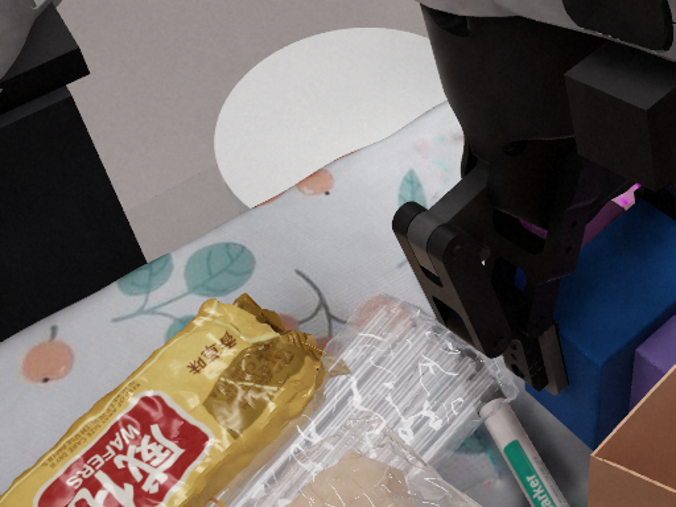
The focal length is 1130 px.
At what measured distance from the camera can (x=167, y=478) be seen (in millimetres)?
433

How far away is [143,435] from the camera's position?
44.6 cm

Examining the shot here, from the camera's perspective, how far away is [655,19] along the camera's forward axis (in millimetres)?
249

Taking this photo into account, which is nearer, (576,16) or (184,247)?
(576,16)

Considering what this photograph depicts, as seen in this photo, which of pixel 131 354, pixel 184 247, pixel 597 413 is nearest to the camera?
pixel 597 413

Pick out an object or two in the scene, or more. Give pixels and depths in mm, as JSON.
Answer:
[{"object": "wafers", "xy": [132, 454], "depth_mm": 441}]

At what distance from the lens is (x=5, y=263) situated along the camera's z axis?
0.699 metres

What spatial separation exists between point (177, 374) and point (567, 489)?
0.163 metres

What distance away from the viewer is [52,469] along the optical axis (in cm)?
44.1

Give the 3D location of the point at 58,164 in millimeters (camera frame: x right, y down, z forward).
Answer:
(-164, -52, 665)

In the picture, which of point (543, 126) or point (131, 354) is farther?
point (131, 354)

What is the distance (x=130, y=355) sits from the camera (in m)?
0.521

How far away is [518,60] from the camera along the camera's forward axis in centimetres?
30.5

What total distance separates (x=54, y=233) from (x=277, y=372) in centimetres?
29.8

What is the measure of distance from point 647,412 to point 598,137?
9.6cm

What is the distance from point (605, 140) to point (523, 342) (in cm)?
13.1

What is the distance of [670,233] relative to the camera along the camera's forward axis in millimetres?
408

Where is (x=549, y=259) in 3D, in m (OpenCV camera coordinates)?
(0.068, 0.002, 0.362)
